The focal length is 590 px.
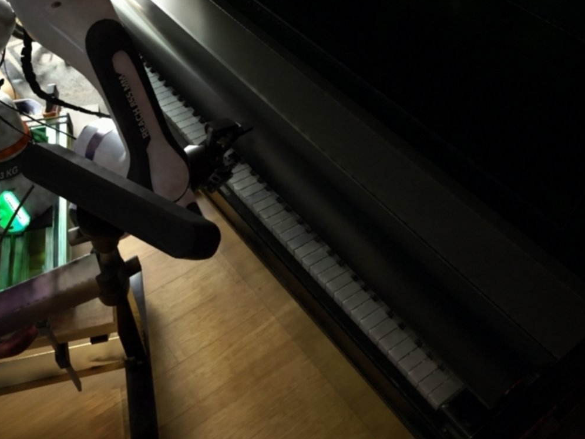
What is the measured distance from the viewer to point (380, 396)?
1.03 metres

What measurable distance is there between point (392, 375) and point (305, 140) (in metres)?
0.48

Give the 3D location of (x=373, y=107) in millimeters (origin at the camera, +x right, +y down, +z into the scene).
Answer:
(165, -228, 1199)

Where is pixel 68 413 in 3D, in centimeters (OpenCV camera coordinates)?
(-63.6, 55.0, 167.9)

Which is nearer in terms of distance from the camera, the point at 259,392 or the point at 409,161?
the point at 409,161

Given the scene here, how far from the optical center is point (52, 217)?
1.11 m

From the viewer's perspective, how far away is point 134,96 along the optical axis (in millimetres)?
721

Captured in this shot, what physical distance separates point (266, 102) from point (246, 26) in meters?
0.30

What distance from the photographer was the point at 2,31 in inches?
36.14

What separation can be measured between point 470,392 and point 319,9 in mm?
794

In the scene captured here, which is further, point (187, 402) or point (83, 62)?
point (187, 402)

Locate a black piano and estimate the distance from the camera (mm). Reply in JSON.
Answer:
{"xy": [454, 315], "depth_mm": 830}

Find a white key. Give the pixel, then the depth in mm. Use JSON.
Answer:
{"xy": [294, 245], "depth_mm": 1122}

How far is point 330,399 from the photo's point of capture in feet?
5.62

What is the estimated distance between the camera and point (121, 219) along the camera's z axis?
0.43 metres

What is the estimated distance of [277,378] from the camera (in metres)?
1.75

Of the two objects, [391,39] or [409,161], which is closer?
[391,39]

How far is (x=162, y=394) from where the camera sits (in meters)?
1.72

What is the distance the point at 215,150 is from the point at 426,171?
0.43m
